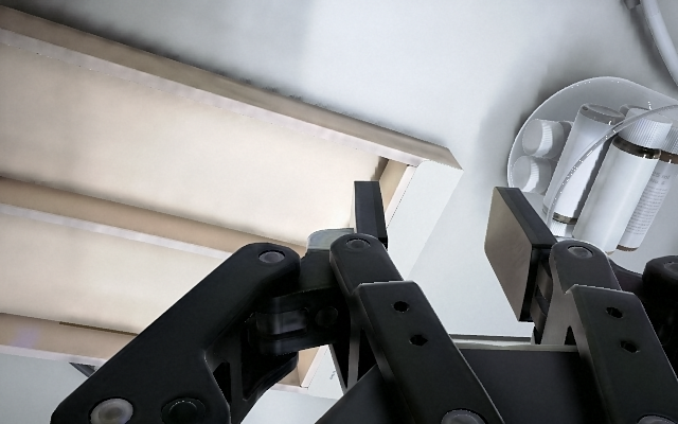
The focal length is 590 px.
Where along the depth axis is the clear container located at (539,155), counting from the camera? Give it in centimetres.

32.0

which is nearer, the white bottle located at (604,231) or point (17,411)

white bottle located at (604,231)

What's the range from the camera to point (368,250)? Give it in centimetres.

12.4

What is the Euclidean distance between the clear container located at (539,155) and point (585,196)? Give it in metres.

0.034

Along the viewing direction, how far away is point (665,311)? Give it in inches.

4.8

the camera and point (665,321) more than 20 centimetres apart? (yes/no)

no

